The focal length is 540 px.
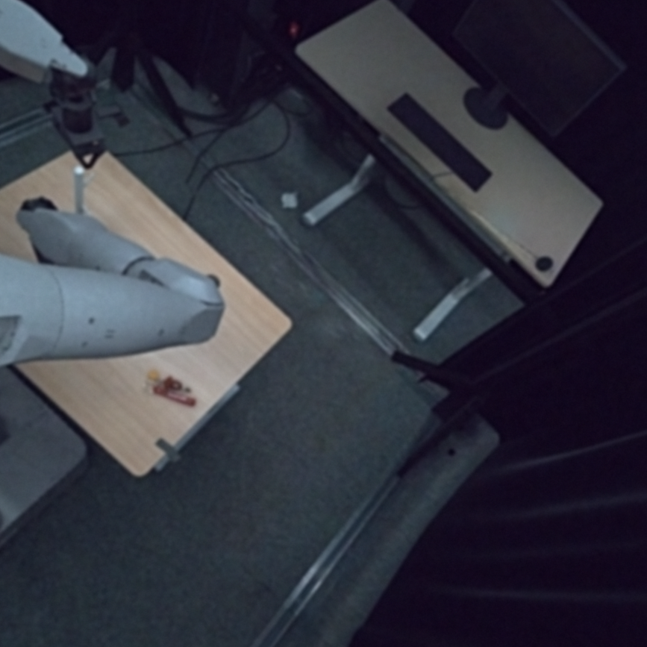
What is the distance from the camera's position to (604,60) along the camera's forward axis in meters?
1.76

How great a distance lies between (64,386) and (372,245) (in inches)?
66.86

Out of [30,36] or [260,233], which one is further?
[260,233]

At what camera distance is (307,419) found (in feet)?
7.08

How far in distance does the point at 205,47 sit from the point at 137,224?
4.198 feet

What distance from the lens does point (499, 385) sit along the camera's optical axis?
226.5cm

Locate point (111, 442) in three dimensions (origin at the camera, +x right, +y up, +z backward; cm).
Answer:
(-49.9, -28.0, -126.1)

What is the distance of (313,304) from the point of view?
94.23 inches

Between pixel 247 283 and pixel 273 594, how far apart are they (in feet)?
3.58

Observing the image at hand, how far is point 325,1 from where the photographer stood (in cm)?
257.6

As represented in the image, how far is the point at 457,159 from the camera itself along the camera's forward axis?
1.93 metres

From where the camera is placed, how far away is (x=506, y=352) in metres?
2.07

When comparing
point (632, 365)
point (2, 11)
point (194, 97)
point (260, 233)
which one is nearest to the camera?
point (2, 11)

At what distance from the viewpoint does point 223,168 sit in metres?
2.52

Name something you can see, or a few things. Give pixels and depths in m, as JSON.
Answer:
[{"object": "red strap keychain", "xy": [157, 390], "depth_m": 1.341}]

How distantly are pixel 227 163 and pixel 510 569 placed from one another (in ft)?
6.46

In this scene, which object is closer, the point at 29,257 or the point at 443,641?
the point at 29,257

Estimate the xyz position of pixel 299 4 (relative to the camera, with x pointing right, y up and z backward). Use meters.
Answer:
(-0.101, 1.340, -2.343)
